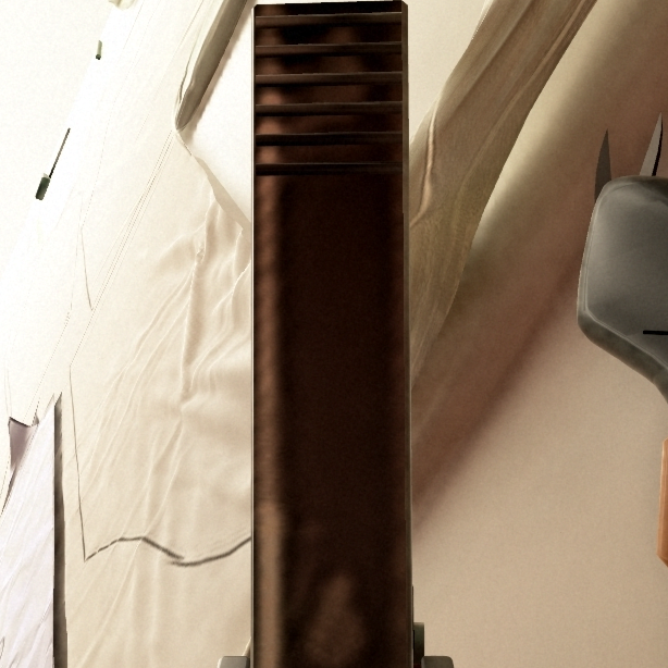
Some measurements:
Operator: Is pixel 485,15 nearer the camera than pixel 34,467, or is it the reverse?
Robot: pixel 485,15
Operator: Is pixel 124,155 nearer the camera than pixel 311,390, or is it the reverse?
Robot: pixel 311,390
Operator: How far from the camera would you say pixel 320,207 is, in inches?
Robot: 4.8
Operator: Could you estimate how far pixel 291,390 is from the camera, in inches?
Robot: 4.8
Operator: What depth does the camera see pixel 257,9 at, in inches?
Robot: 5.0
